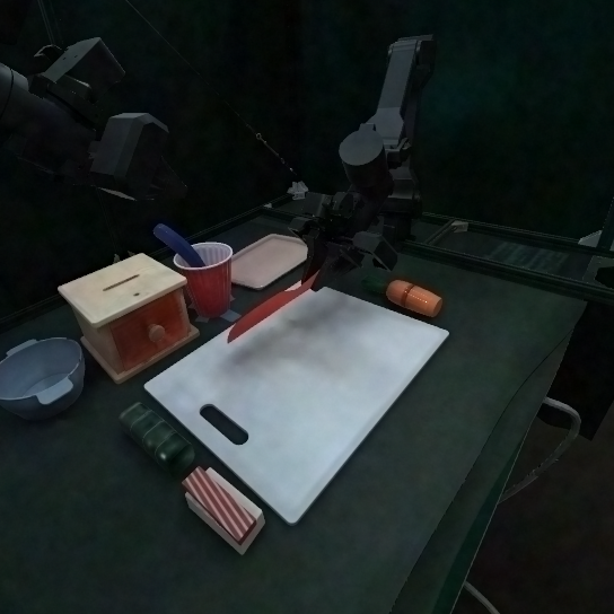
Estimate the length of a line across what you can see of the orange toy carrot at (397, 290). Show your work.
True span ≈ 14.2 cm
Edges: (366, 276), (440, 310)
Span in pixels = √((440 − 366)² + (310 − 276)²) = 81 px
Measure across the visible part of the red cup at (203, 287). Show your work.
True span ≈ 13.4 cm
Edges: (203, 242), (203, 317)
Span in pixels = 317 − 242 = 75 px
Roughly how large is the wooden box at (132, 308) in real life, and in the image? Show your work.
True span ≈ 18.0 cm
Edges: (112, 264), (156, 361)
Span in pixels = √((156 − 112)² + (361 − 264)²) = 107 px
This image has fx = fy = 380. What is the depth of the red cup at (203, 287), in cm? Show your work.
Distance from the camera = focal length × true span / span in pixels = 380 × 13.4 / 75 = 67.9 cm
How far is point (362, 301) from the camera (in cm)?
66.3
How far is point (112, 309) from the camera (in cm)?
52.0
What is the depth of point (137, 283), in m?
0.578
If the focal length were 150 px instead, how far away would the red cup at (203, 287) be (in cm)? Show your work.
Distance from the camera = focal length × true span / span in pixels = 150 × 13.4 / 75 = 26.8 cm
